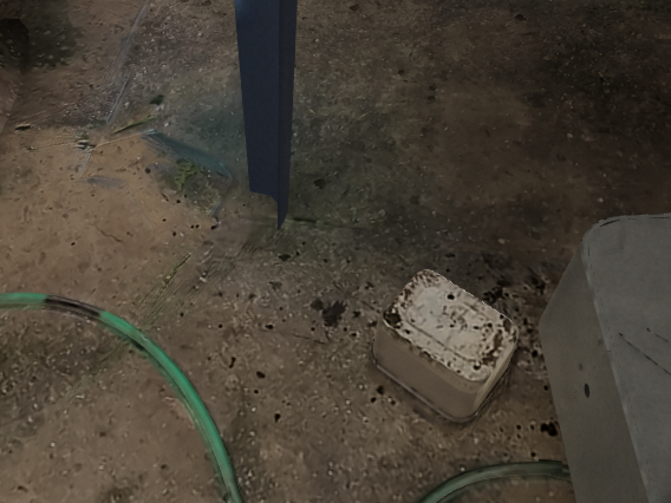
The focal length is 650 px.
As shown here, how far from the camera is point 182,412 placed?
2.776 feet

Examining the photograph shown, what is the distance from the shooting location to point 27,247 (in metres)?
0.99

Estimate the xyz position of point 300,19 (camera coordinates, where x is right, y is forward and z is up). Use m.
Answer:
(-0.067, 1.255, 0.444)

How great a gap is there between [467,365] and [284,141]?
0.36m

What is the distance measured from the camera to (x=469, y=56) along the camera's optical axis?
3.878 ft

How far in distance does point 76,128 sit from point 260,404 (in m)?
0.61

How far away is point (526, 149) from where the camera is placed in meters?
1.06

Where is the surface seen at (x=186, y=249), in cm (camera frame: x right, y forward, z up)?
(-22.7, 98.3, 0.3)

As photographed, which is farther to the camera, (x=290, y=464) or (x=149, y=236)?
(x=149, y=236)

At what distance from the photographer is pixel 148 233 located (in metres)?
1.00

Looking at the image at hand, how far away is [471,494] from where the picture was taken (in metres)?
0.79

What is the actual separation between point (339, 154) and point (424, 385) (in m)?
0.43

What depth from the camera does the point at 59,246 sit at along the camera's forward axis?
988mm

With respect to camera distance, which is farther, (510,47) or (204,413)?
(510,47)

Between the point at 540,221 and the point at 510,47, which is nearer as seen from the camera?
the point at 540,221

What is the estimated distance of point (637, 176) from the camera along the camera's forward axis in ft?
3.37

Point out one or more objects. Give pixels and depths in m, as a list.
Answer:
- green garden hose (217,448): 0.807 m
- white upturned tub (416,333): 0.784 m

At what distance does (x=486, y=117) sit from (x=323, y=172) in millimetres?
290
